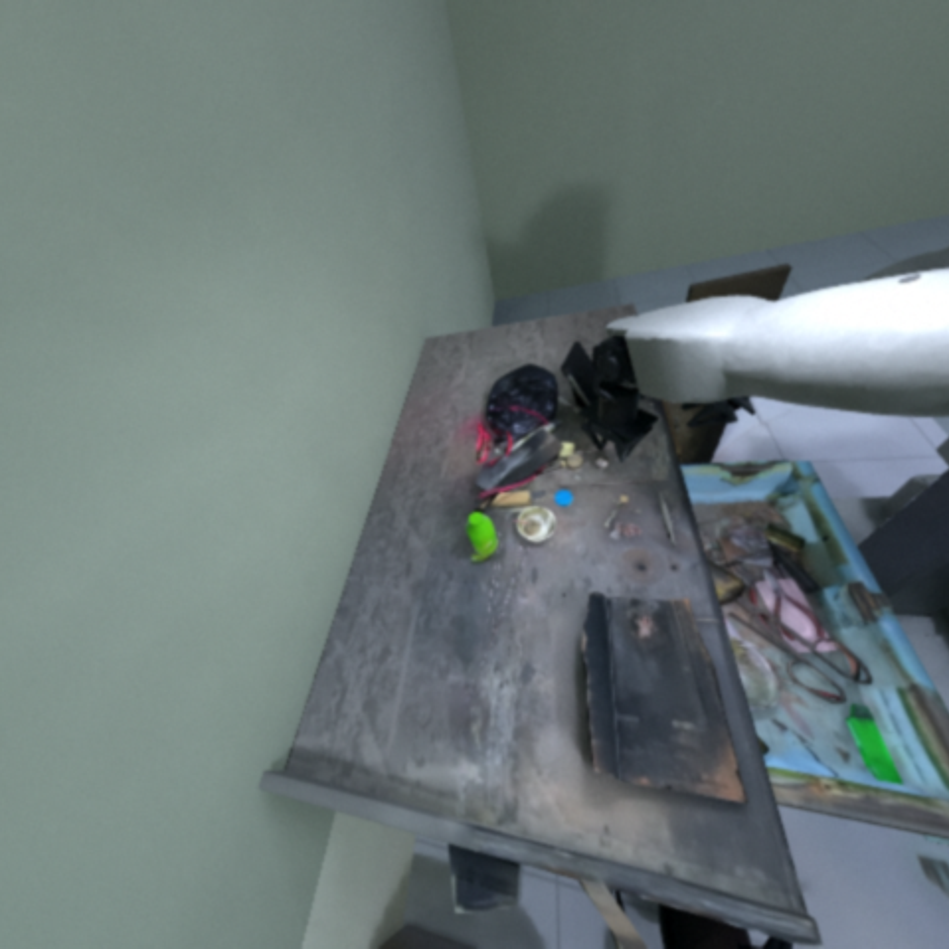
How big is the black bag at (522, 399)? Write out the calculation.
True size ≈ 18.8 cm
Edge pixels: (484, 418), (557, 382)
Size in pixels = √((557 − 484)² + (418 − 382)²) = 81 px
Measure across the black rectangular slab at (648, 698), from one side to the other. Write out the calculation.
True size ≈ 16.7 cm
Edge pixels: (587, 704), (721, 692)
Size in pixels = √((721 − 587)² + (704 − 692)²) = 135 px
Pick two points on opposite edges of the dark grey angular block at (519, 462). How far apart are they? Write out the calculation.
True size ≈ 19.2 cm
Edge pixels: (479, 488), (557, 439)
Size in pixels = √((557 − 479)² + (488 − 439)²) = 92 px
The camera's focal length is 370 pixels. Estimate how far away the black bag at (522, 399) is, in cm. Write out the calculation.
Depth = focal length × true size / size in pixels = 370 × 18.8 / 81 = 85.9 cm
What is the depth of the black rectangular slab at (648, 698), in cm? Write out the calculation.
Depth = focal length × true size / size in pixels = 370 × 16.7 / 135 = 45.8 cm
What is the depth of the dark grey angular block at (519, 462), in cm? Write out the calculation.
Depth = focal length × true size / size in pixels = 370 × 19.2 / 92 = 77.2 cm
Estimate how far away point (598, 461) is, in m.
0.714
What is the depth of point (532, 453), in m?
0.739
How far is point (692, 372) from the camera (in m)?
0.404
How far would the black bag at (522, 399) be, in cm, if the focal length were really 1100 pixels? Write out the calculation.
Depth = focal length × true size / size in pixels = 1100 × 18.8 / 81 = 255.3 cm
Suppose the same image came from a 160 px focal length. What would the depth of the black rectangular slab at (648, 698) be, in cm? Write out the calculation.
Depth = focal length × true size / size in pixels = 160 × 16.7 / 135 = 19.8 cm
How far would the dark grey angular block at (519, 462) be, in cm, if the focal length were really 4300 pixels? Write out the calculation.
Depth = focal length × true size / size in pixels = 4300 × 19.2 / 92 = 897.4 cm
